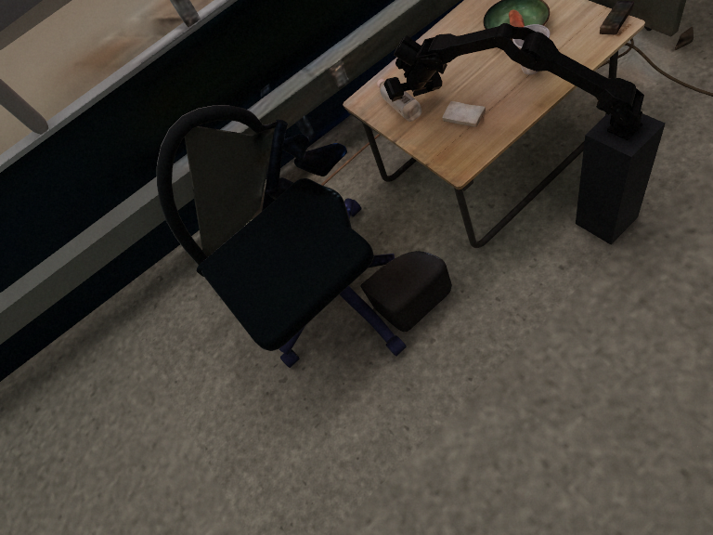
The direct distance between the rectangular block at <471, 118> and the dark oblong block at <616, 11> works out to 0.57m.
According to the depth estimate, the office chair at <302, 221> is 1.60m from the camera.
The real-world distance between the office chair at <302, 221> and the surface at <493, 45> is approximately 0.73m.
